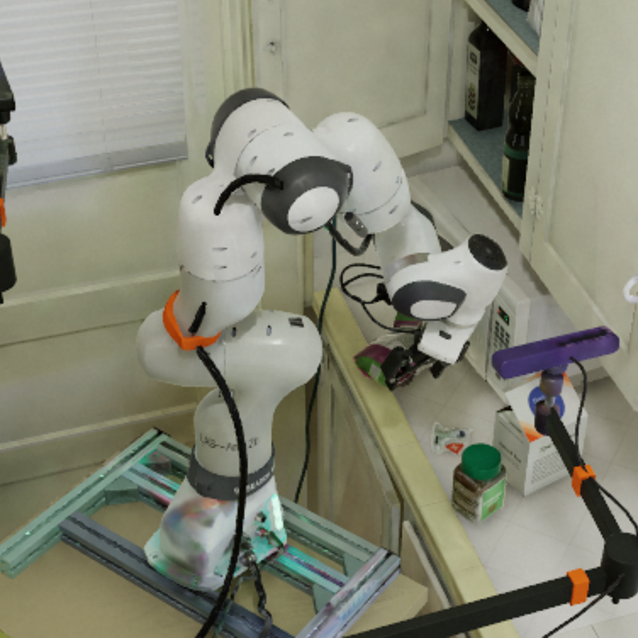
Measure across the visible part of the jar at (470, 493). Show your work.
True size ~ 9.0 cm
Edge pixels: (451, 493), (505, 493)
Size in the image = 505 - 451 = 54 px
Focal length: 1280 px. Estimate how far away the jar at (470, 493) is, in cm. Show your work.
Depth = focal length * true size / size in the image = 1280 * 9.0 / 54 = 213.3 cm
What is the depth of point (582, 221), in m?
1.97
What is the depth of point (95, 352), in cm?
272.6
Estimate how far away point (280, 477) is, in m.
2.94
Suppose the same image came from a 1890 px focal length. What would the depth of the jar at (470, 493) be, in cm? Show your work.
Depth = focal length * true size / size in the image = 1890 * 9.0 / 54 = 315.0 cm
